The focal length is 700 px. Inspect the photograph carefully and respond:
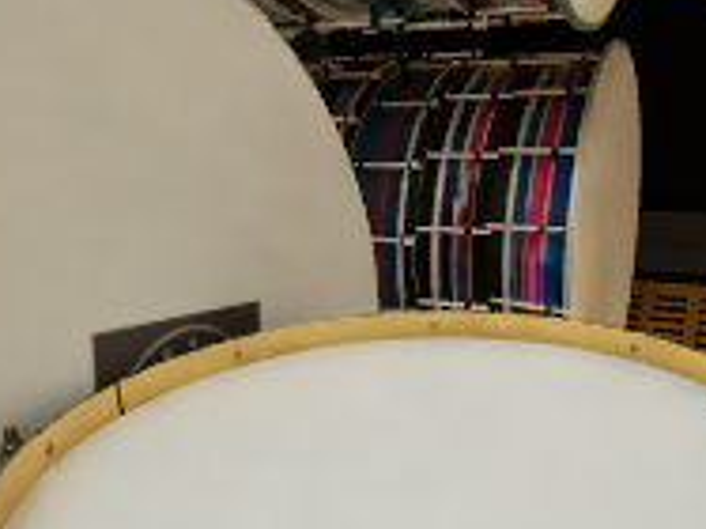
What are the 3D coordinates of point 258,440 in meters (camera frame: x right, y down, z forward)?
(-0.039, 0.076, 0.300)

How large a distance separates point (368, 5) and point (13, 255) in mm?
398

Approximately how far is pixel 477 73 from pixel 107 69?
59.7 centimetres

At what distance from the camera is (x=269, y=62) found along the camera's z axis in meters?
0.433

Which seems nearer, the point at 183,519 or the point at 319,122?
the point at 183,519

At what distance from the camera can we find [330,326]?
41.1cm

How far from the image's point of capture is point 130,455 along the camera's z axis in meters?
0.295

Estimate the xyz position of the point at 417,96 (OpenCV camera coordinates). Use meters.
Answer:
(0.083, -0.198, 0.855)

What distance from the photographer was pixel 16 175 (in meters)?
0.297

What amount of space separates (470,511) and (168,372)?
185 mm

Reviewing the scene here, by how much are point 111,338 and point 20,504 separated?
0.093m

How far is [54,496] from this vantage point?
0.267 m

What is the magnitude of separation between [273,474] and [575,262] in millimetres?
516

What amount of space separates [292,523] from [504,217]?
1.808 ft

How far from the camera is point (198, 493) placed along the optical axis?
0.856ft

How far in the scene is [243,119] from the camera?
0.415 metres

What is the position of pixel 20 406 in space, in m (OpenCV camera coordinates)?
(-0.134, 0.060, 0.300)

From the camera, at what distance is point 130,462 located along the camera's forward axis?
28.9 cm

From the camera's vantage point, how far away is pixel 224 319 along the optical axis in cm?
40.8
